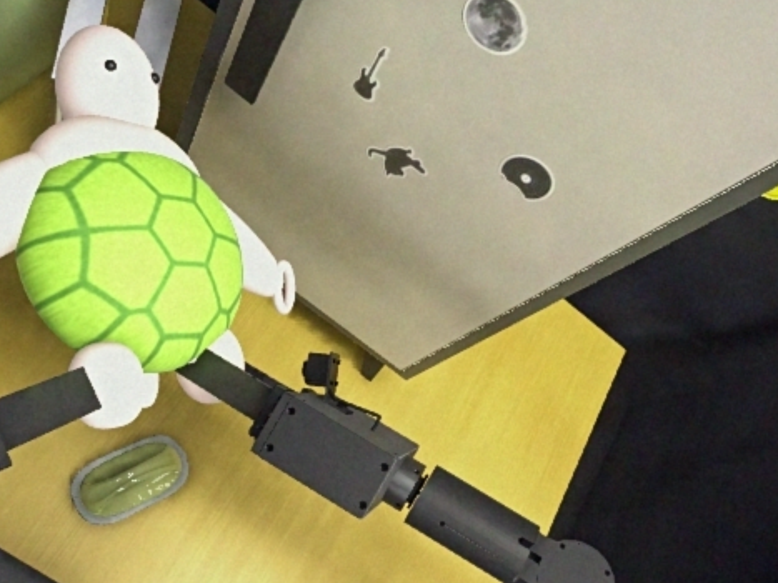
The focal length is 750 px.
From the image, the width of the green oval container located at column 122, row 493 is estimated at 78 millimetres.
